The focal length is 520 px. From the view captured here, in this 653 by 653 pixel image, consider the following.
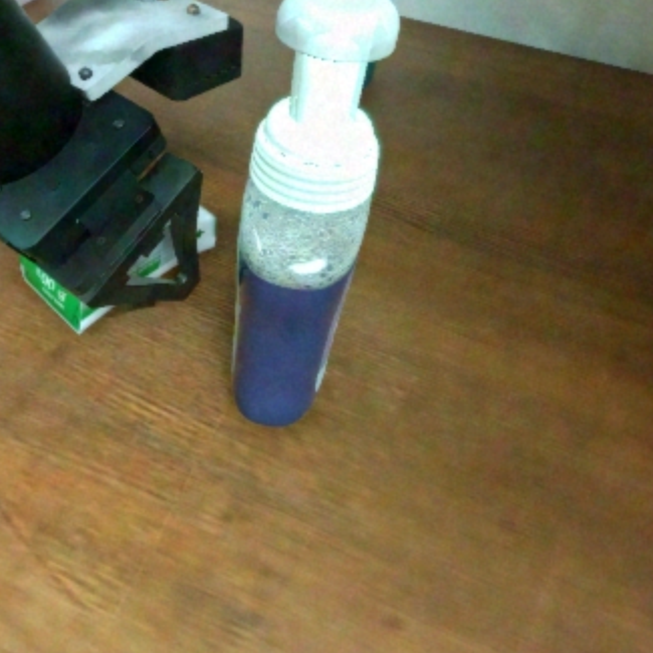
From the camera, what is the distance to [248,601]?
0.634 feet

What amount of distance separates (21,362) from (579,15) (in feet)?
2.166

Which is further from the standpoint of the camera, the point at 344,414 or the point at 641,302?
the point at 641,302

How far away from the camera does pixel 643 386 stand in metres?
0.287

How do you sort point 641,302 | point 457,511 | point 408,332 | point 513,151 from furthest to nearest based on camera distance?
point 513,151 > point 641,302 > point 408,332 > point 457,511

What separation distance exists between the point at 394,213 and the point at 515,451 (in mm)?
170

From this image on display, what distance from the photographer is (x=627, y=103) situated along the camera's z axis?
0.530m

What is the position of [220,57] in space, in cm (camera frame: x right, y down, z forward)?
(-4.6, -11.5, 20.5)

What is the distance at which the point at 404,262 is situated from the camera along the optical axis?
320 millimetres

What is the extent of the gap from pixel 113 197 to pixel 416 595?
0.595 feet

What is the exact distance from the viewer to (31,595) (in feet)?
0.596

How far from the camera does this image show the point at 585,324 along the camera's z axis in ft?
1.018

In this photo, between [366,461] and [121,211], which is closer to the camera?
[121,211]

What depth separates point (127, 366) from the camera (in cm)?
24.2

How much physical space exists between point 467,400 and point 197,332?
0.137 metres

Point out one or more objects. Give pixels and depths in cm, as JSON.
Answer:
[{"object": "pump soap bottle", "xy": [272, 368], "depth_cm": 20.3}]

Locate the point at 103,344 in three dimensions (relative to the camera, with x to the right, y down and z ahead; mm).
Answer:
(-110, 8, 247)

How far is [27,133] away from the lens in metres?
0.158
